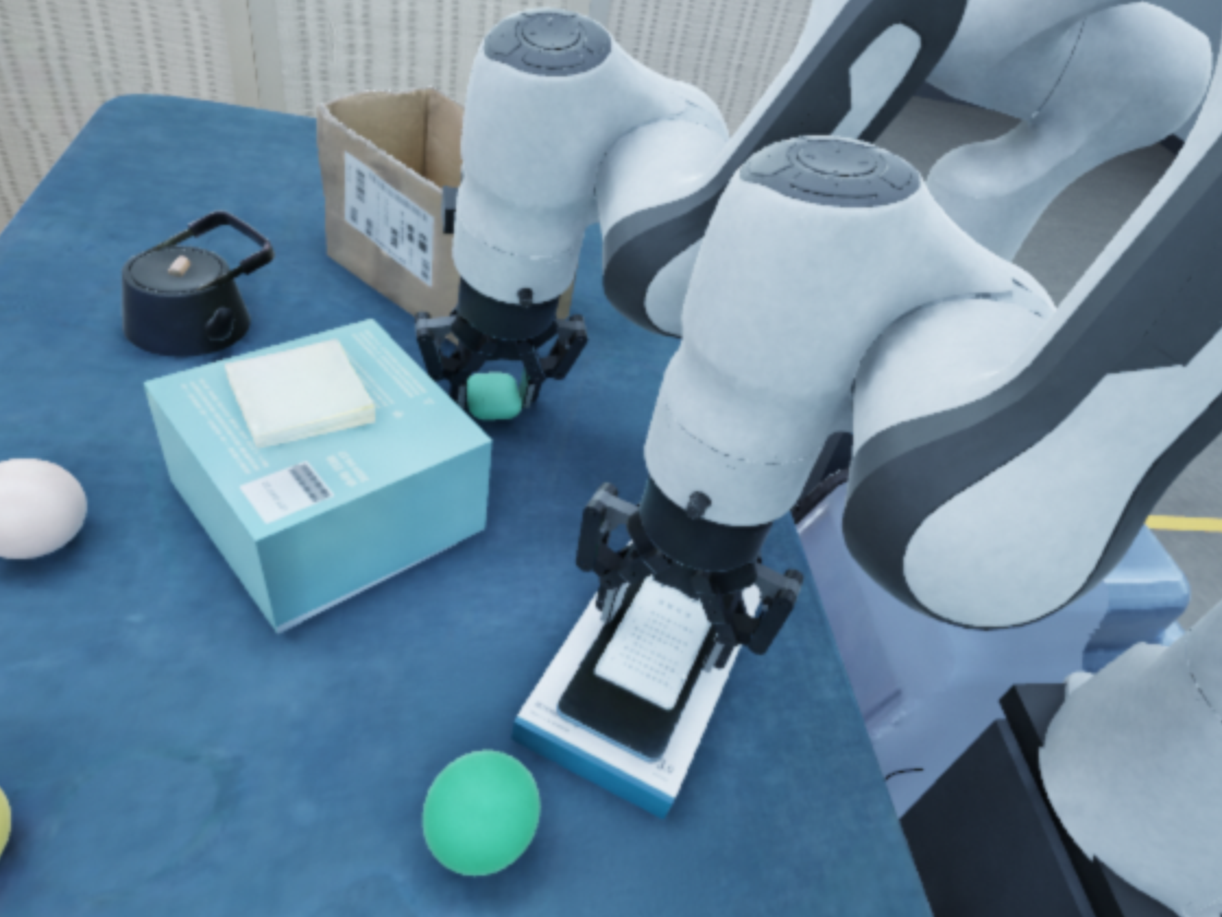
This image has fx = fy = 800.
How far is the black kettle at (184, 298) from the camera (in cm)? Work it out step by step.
Real size ~ 13.8 cm
Edge pixels: (124, 333), (272, 249)
Size in the image = sqrt((272 - 124)**2 + (333 - 249)**2) = 170 px
Depth = focal length * real size / size in the image = 800 * 13.8 / 170 = 64.9 cm
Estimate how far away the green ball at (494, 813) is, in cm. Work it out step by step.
Real size ~ 6.0 cm
Edge pixels: (423, 813), (538, 813)
Size in the image = 538 - 423 = 115 px
Depth = focal length * real size / size in the image = 800 * 6.0 / 115 = 41.7 cm
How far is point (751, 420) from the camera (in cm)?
36.3
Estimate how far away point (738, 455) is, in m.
0.373
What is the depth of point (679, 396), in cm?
38.0
